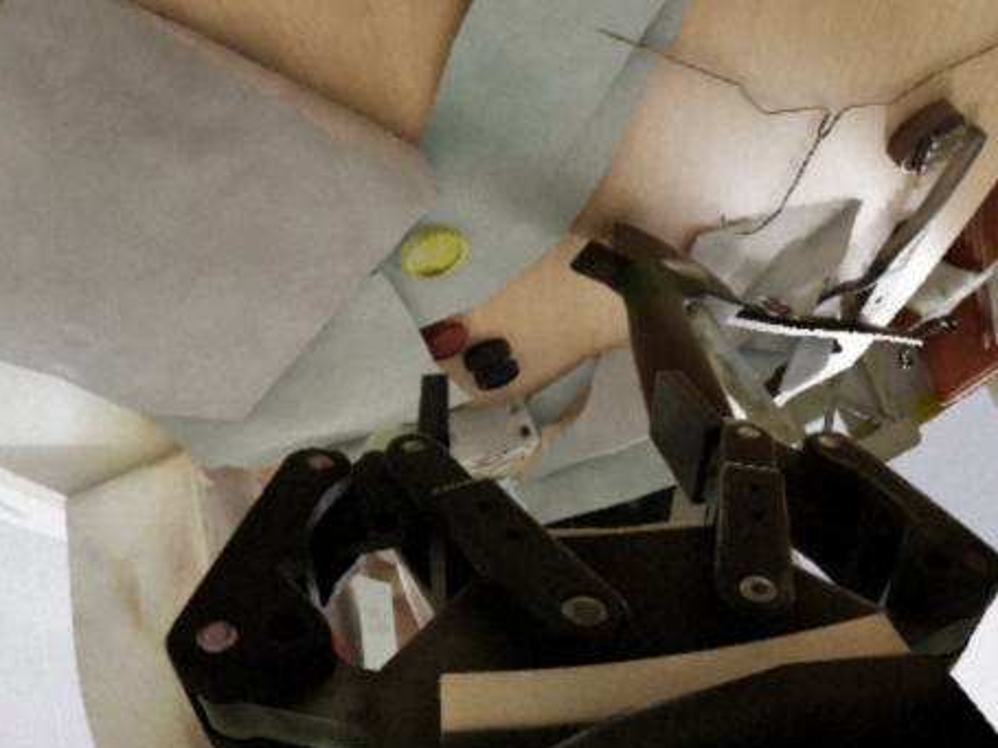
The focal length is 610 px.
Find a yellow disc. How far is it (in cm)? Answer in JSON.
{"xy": [424, 248], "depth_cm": 27.4}
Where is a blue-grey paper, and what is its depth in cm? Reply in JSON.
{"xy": [542, 1], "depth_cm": 18.2}
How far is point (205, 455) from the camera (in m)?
0.343
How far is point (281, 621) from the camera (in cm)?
7.7
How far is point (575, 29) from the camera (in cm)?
19.6
